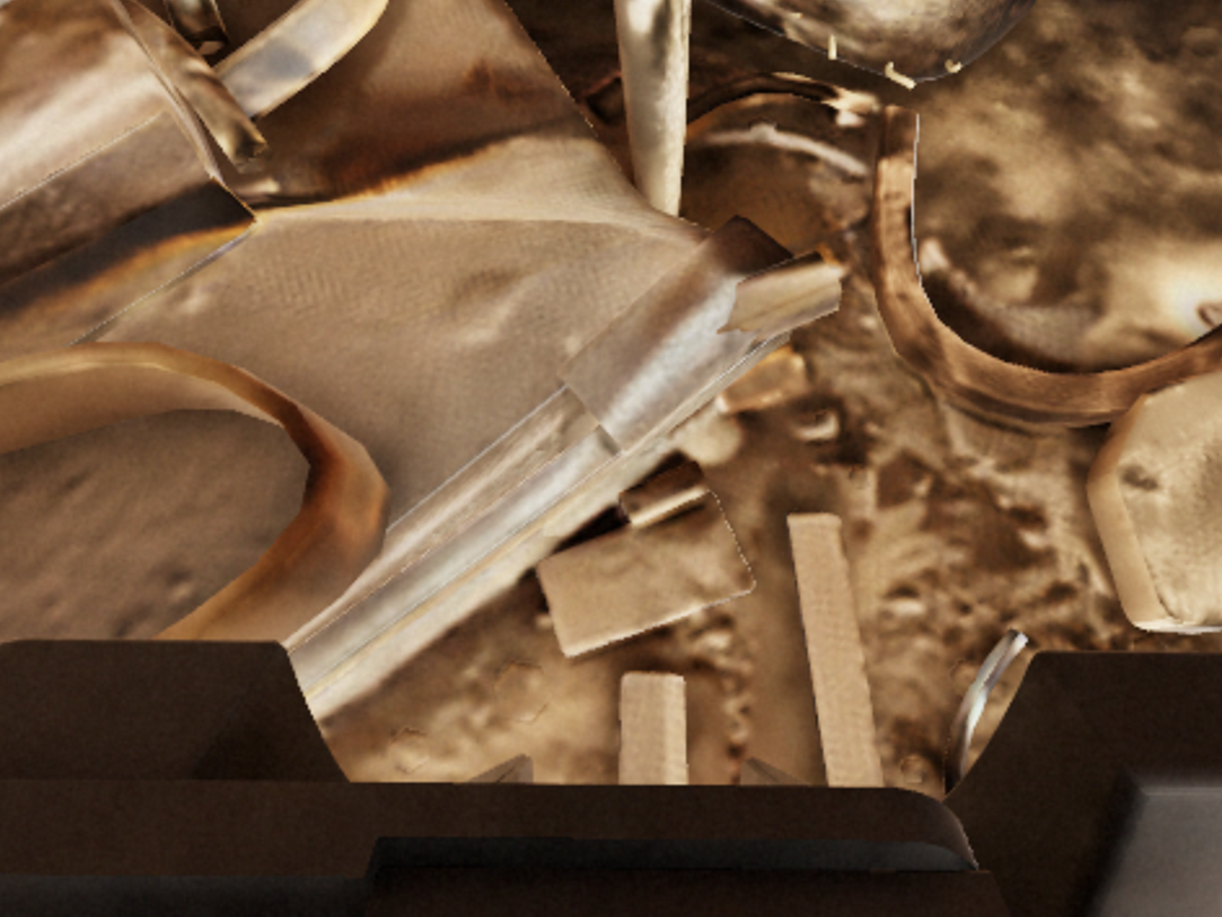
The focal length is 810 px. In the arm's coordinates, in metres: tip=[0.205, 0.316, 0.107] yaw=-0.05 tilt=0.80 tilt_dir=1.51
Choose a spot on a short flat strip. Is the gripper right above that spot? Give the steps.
Short flat strip: at (640, 762)
Spot straight below the gripper: (633, 762)
Gap right in the picture: about 0.002 m
Gap up in the picture: about 0.000 m
Picture right, in the arm's axes = (cos(yaw), sin(yaw)) = (cos(-0.05), sin(-0.05)) = (0.999, -0.050)
Picture up, in the arm's axes = (-sin(yaw), cos(yaw)) = (0.050, 0.999)
Move = gap right * picture right + gap up * picture up = 0.002 * (0.999, -0.050) + 0.000 * (0.050, 0.999) = (0.002, 0.000) m
Target = tip + move = (0.205, 0.316) + (0.002, 0.000) = (0.207, 0.316) m
Distance to move = sqrt(0.002^2 + 0.000^2) = 0.002 m
Lined up (within 0.02 m)? 0.002 < 0.02, so yes
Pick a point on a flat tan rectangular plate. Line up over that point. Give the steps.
Flat tan rectangular plate: at (643, 563)
Spot straight below the gripper: (633, 762)
Gap right in the picture: about 0.003 m
Gap up in the picture: about 0.048 m
Picture right, in the arm's axes = (cos(yaw), sin(yaw)) = (cos(-0.05), sin(-0.05)) = (0.999, -0.050)
Picture up, in the arm's axes = (-sin(yaw), cos(yaw)) = (0.050, 0.999)
Move = gap right * picture right + gap up * picture up = 0.003 * (0.999, -0.050) + 0.048 * (0.050, 0.999) = (0.005, 0.048) m
Target = tip + move = (0.205, 0.316) + (0.005, 0.048) = (0.210, 0.364) m
Distance to move = sqrt(0.005^2 + 0.048^2) = 0.048 m
Lined up to begin with (within 0.02 m)? 0.048 >= 0.02, so no
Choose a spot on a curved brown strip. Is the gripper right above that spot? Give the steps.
Curved brown strip: at (982, 379)
Spot straight below the gripper: (633, 762)
Gap right in the picture: about 0.094 m
Gap up in the picture: about 0.098 m
Picture right, in the arm's axes = (cos(yaw), sin(yaw)) = (cos(-0.05), sin(-0.05)) = (0.999, -0.050)
Picture up, in the arm's axes = (-sin(yaw), cos(yaw)) = (0.050, 0.999)
Move = gap right * picture right + gap up * picture up = 0.094 * (0.999, -0.050) + 0.098 * (0.050, 0.999) = (0.099, 0.093) m
Target = tip + move = (0.205, 0.316) + (0.099, 0.093) = (0.304, 0.409) m
Distance to move = sqrt(0.099^2 + 0.093^2) = 0.136 m
Lined up (within 0.02 m)? 0.136 >= 0.02, so no
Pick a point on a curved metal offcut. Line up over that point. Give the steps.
Curved metal offcut: at (340, 1)
Spot straight below the gripper: (633, 762)
Gap right in the picture: about -0.066 m
Gap up in the picture: about 0.156 m
Picture right, in the arm's axes = (cos(yaw), sin(yaw)) = (cos(-0.05), sin(-0.05)) = (0.999, -0.050)
Picture up, in the arm's axes = (-sin(yaw), cos(yaw)) = (0.050, 0.999)
Move = gap right * picture right + gap up * picture up = -0.066 * (0.999, -0.050) + 0.156 * (0.050, 0.999) = (-0.058, 0.159) m
Target = tip + move = (0.205, 0.316) + (-0.058, 0.159) = (0.147, 0.475) m
Distance to move = sqrt((-0.058)^2 + 0.159^2) = 0.169 m
Lined up to begin with (within 0.02 m)? 0.169 >= 0.02, so no
